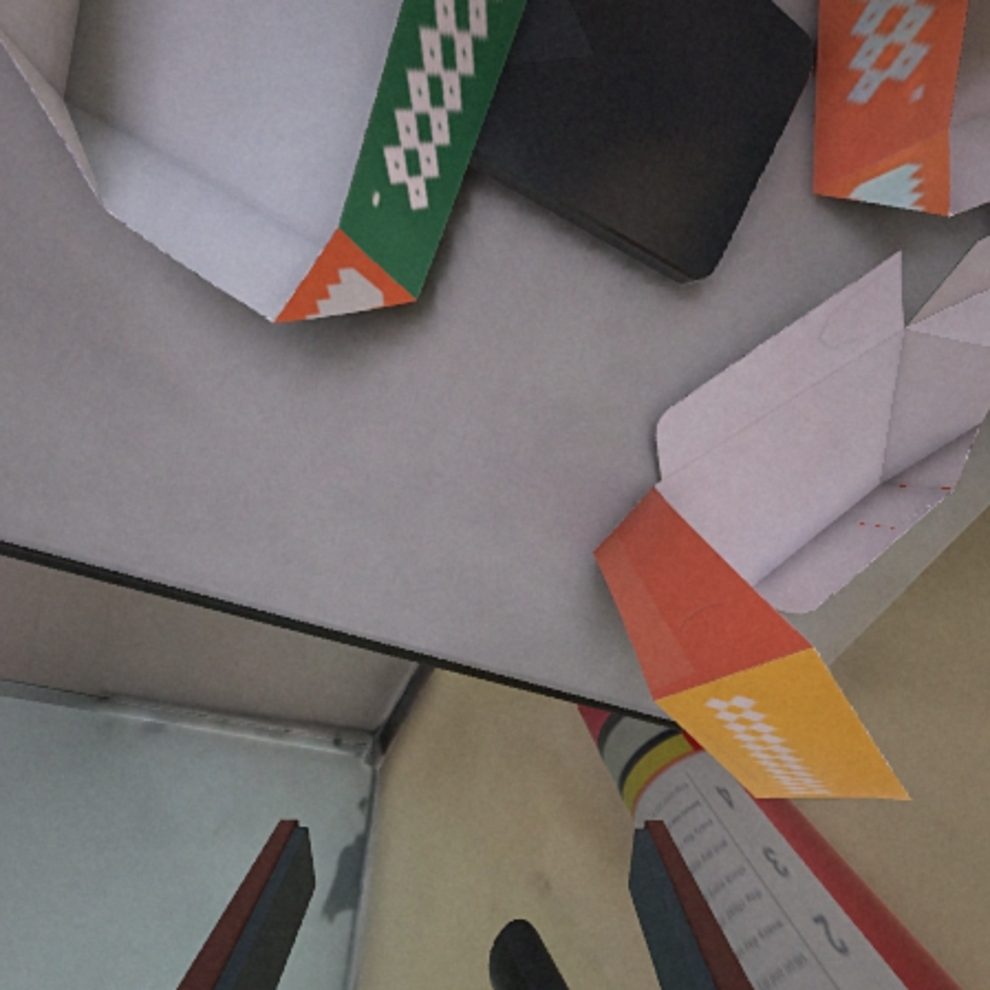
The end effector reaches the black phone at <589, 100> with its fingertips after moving 3.7cm to the right, 20.9cm up and 5.7cm forward.
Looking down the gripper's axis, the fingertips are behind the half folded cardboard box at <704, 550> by 3.3cm.
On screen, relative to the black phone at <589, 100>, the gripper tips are lower.
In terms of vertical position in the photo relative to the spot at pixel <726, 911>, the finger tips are further up.
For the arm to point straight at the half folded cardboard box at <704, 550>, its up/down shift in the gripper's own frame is 6.4cm up.
